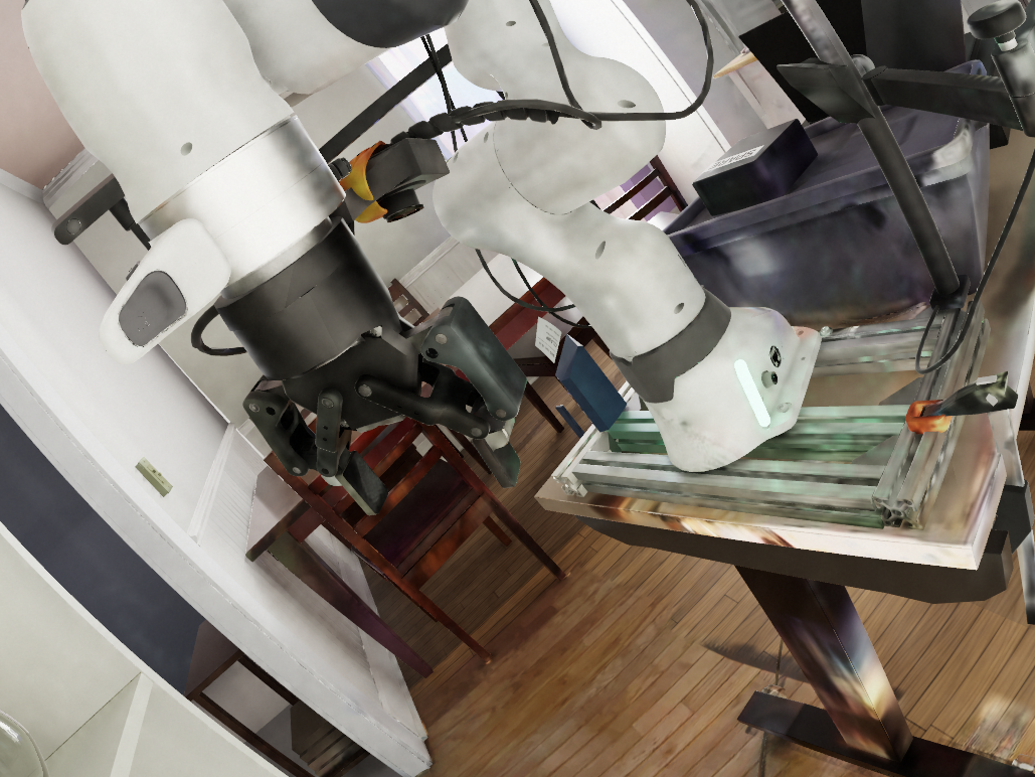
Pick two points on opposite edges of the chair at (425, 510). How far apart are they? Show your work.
Actual span ≈ 41.4 cm
Edges: (370, 565), (469, 467)
Span in the image = √((469 - 370)² + (565 - 467)²) = 139 px
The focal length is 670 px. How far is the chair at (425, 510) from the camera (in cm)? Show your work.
Distance from the camera = focal length · actual span / span in the image = 670 · 41.4 / 139 = 199.6 cm
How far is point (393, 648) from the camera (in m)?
2.105
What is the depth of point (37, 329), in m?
1.638
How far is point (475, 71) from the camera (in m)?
0.564
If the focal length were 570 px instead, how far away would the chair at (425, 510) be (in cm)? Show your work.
Distance from the camera = focal length · actual span / span in the image = 570 · 41.4 / 139 = 169.8 cm
